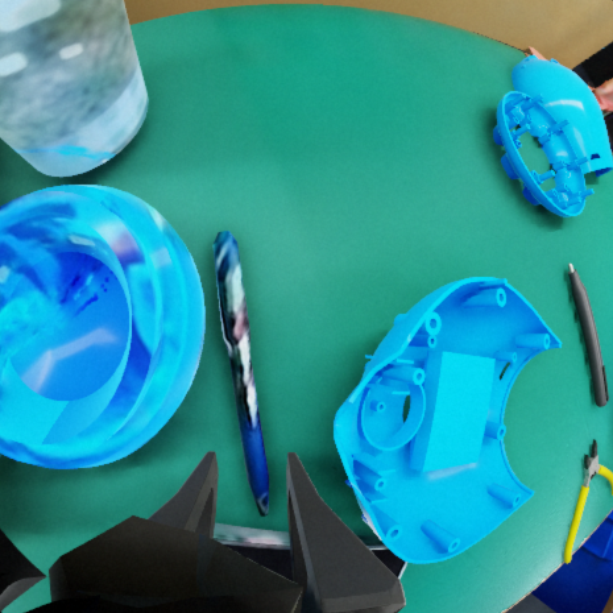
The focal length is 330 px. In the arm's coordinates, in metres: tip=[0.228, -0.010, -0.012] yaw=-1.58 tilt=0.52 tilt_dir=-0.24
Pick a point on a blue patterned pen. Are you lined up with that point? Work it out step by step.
Blue patterned pen: pixel (245, 385)
Spot straight below the gripper: (248, 446)
Gap right in the image ≈ -0.001 m
Gap up in the image ≈ 0.029 m
Image right, in the arm's axes = (cos(yaw), sin(yaw)) = (cos(-1.58), sin(-1.58)) = (-0.009, -1.000)
Image up, in the arm's axes = (-sin(yaw), cos(yaw)) = (1.000, -0.009)
Move = gap right * image right + gap up * image up = -0.001 * (-0.009, -1.000) + 0.029 * (1.000, -0.009) = (0.029, 0.001) m
Goal = tip + move = (0.228, -0.010) + (0.029, 0.001) = (0.257, -0.009) m
Length of the move = sqrt(0.029^2 + 0.001^2) = 0.029 m
Lined up (within 0.02 m)? 0.029 >= 0.02, so no
